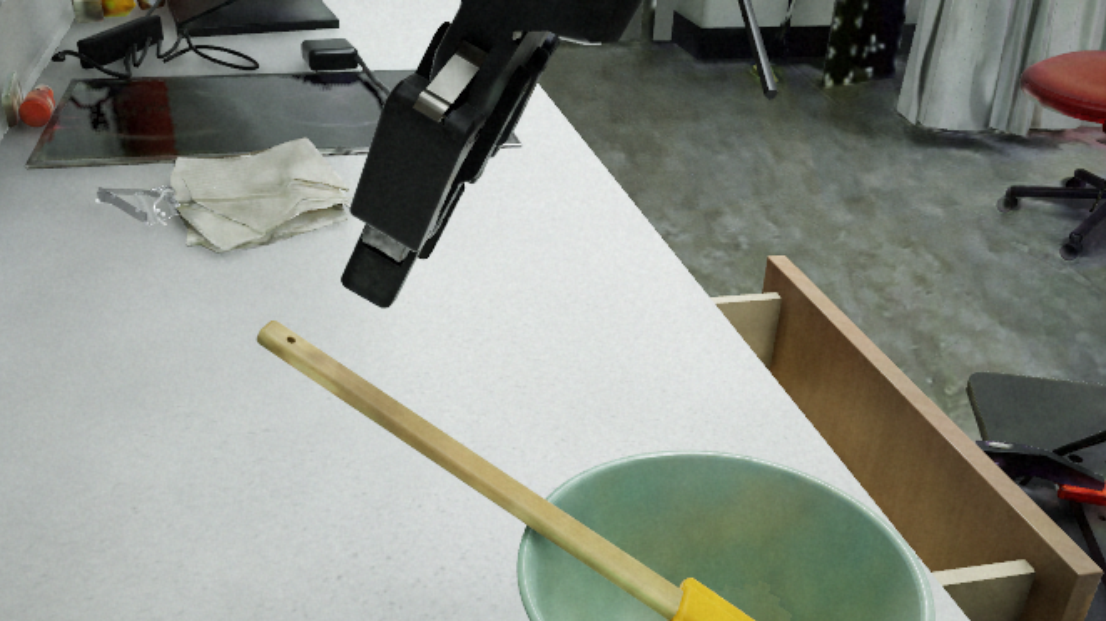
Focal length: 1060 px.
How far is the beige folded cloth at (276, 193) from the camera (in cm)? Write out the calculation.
Physical span ≈ 14.9 cm
Edge pixels: (177, 209), (343, 183)
Span in the image = √((343 - 177)² + (209 - 183)²) = 168 px
Distance = focal length × physical span / span in the image = 1060 × 14.9 / 168 = 94.0 cm
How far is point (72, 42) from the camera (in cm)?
144.6
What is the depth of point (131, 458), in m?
0.634
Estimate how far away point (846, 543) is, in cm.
47.9
